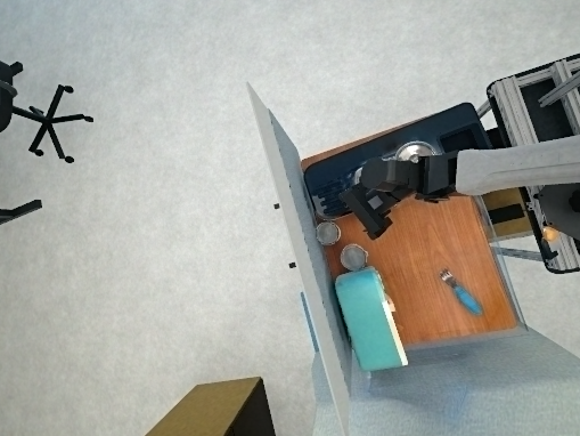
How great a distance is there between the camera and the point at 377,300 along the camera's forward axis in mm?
530

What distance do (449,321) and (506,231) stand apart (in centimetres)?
69.6

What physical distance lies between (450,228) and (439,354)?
0.376 m

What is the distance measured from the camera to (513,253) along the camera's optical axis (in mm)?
736

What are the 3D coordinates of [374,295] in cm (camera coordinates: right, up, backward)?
(19.1, -17.1, -53.2)

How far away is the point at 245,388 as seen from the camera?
4.485 feet

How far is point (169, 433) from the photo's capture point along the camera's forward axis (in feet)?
3.784

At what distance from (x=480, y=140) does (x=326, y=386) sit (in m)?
0.791

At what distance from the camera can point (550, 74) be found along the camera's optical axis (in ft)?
1.856

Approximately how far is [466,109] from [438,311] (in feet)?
1.720

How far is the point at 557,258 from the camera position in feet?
1.736

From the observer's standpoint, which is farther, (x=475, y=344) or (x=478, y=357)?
(x=475, y=344)

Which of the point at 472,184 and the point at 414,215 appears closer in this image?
the point at 472,184

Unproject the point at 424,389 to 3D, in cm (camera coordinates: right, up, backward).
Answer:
(33.9, -42.7, -59.5)

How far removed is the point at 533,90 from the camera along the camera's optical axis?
0.590m

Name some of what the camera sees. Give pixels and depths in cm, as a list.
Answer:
- fork (451, 282): 62.4 cm

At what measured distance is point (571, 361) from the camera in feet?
1.814

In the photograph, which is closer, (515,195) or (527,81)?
(527,81)
